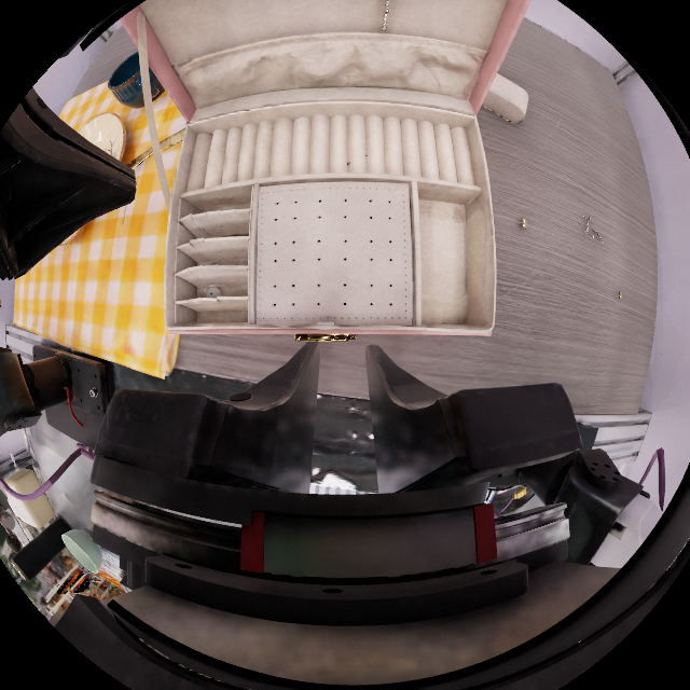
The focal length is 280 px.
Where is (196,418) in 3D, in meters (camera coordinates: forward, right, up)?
(0.033, -0.020, -0.010)

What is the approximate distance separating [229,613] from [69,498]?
679 mm

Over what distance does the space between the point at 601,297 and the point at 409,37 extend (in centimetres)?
34.4

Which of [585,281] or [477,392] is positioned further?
[585,281]

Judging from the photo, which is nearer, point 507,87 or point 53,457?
point 507,87

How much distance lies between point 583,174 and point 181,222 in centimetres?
45.7

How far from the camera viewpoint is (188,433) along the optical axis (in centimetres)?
3.2

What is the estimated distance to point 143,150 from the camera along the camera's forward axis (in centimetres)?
22.1

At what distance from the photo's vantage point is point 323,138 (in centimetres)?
16.3

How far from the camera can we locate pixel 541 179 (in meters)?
0.226

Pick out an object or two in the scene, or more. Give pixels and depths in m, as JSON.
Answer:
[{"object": "pink jewelry box", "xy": [388, 122], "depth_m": 0.161}]

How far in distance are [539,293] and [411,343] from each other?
0.510 feet

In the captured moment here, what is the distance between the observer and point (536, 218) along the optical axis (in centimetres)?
23.3

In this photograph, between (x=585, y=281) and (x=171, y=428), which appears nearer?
(x=171, y=428)

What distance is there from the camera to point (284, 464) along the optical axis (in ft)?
0.230

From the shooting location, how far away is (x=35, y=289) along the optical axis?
244 mm

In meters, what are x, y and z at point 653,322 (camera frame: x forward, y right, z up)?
(0.243, 0.487, 0.035)

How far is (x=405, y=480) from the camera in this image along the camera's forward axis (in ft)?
0.197
